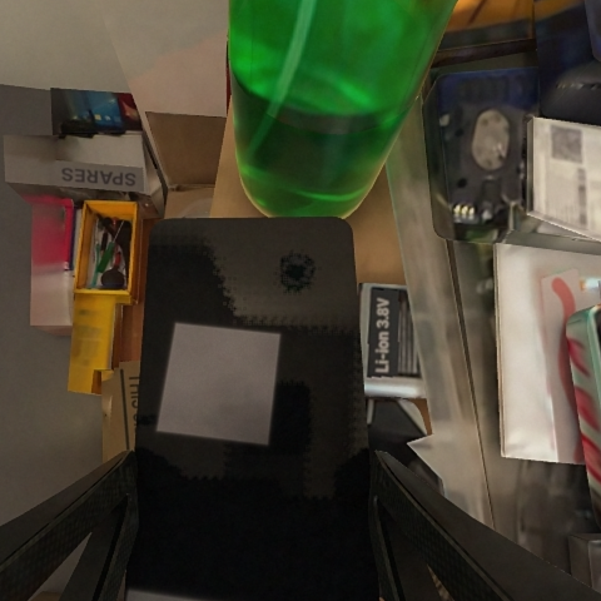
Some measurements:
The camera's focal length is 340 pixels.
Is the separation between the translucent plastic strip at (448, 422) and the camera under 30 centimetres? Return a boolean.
true
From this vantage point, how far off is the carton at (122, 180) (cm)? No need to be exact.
Estimated at 81 centimetres.
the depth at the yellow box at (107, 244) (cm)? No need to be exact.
Looks like 82 centimetres.
